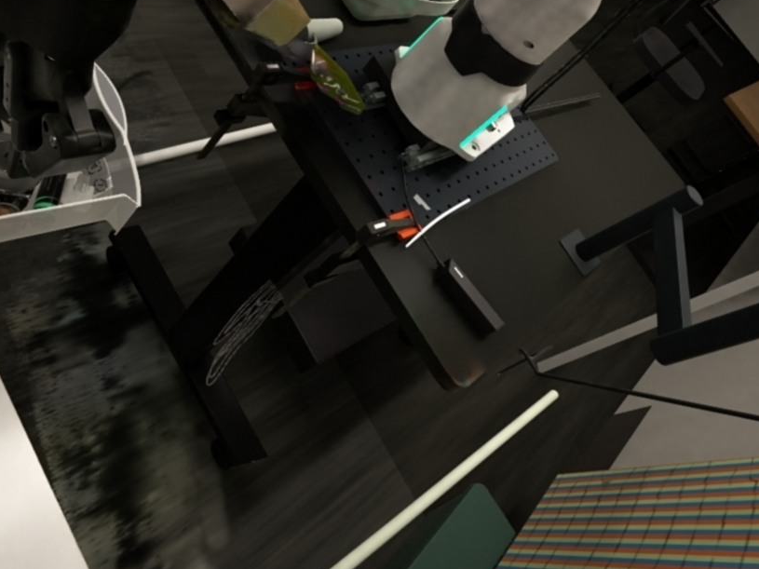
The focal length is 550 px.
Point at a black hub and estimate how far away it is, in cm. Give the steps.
Pixel: (469, 304)
Edges: (443, 269), (493, 331)
Apparent span = √((493 − 443)² + (331 − 269)²) = 80 px
Actual span ≈ 9.2 cm
Depth = focal length × actual span ÷ apparent span = 550 × 9.2 ÷ 80 = 63.2 cm
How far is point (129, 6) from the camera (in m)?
0.243
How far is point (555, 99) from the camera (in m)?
1.088
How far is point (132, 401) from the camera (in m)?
1.246
